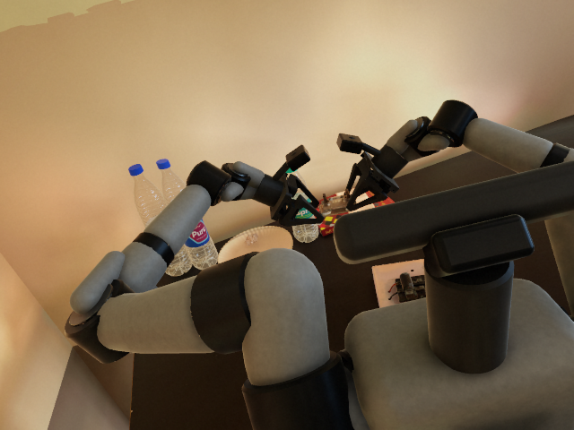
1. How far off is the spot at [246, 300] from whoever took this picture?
34.9 cm
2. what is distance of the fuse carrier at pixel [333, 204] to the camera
83.0 cm
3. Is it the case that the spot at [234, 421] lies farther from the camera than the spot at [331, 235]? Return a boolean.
false
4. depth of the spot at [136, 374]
79.6 cm
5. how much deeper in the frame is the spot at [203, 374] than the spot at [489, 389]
44.5 cm
